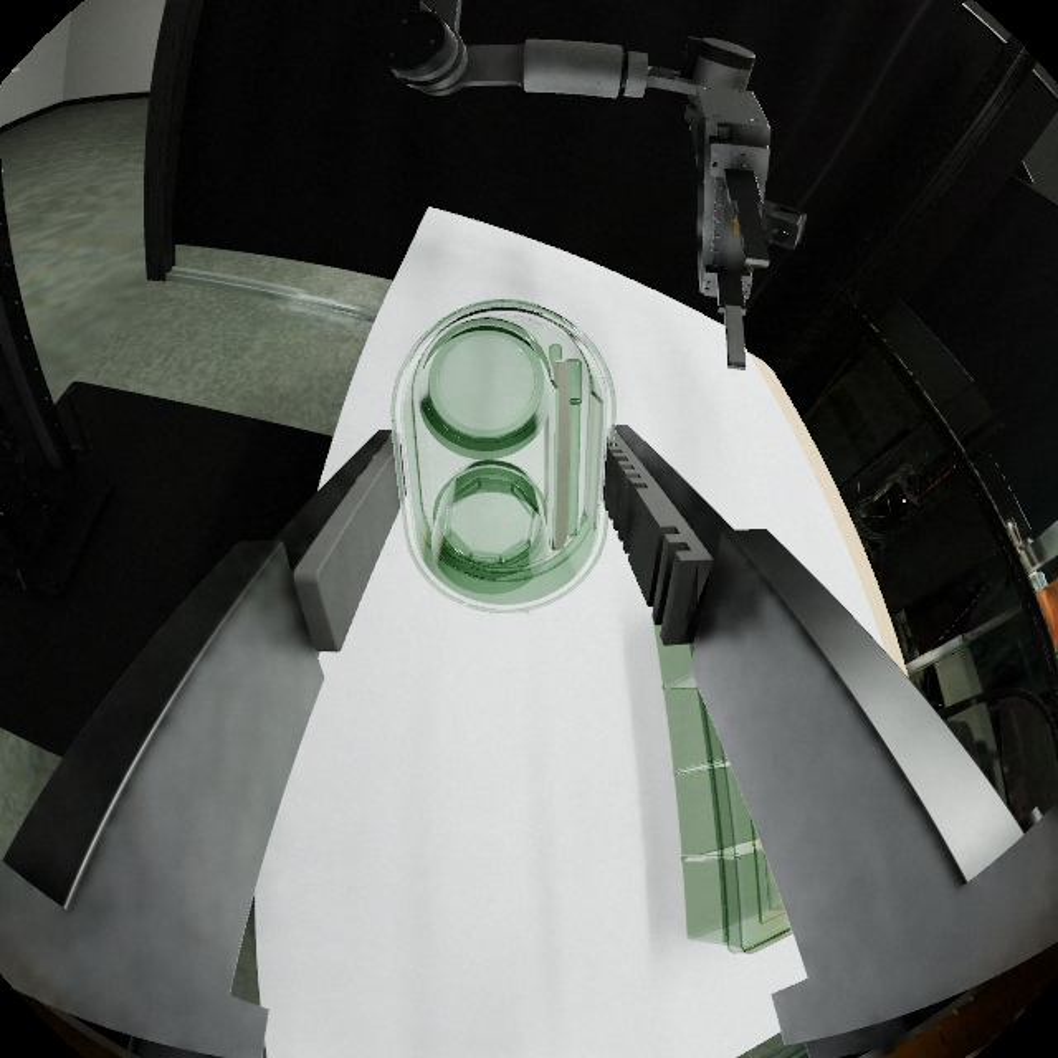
(1) Guess how far the oval plastic case is from the lens. Measure in mm. Tell me briefly.
Solution: 85 mm, roughly.
(2) What does the oval plastic case measure across? Measure in mm. Tell me briefly.
Solution: I'd say 38 mm.
